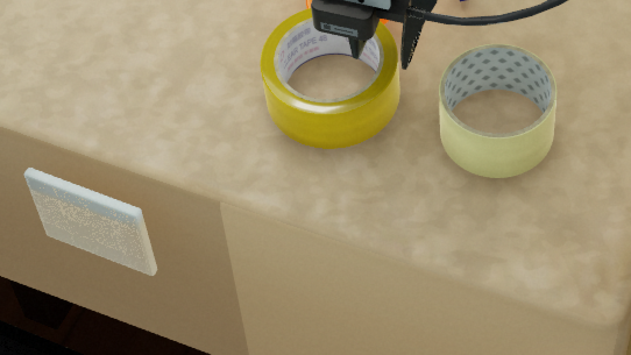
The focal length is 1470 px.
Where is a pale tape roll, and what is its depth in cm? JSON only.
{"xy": [530, 146], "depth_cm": 105.2}
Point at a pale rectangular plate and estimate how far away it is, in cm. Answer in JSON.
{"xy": [89, 210], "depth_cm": 109.6}
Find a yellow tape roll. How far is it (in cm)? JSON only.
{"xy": [338, 121], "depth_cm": 107.0}
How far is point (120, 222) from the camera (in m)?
1.11
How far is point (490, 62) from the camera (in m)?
1.10
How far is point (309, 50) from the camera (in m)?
1.14
